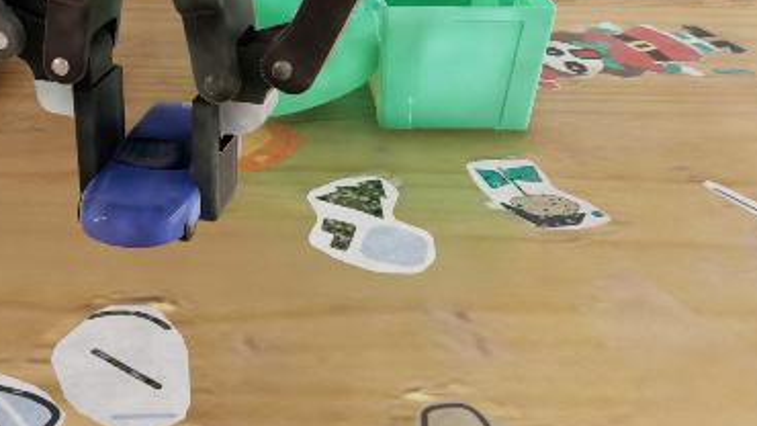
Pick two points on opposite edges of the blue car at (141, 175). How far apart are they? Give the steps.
True span ≈ 2.7 cm
Endpoints: (96, 175), (192, 175)
Span in the image = 192 − 96 = 96 px
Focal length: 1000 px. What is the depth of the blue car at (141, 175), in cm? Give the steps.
Distance = focal length × true span ÷ span in the image = 1000 × 2.7 ÷ 96 = 28.1 cm
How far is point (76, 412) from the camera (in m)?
0.293
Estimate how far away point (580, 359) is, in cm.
31.7
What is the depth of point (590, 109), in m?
0.491
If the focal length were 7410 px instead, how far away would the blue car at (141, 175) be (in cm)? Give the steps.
Distance = focal length × true span ÷ span in the image = 7410 × 2.7 ÷ 96 = 208.4 cm
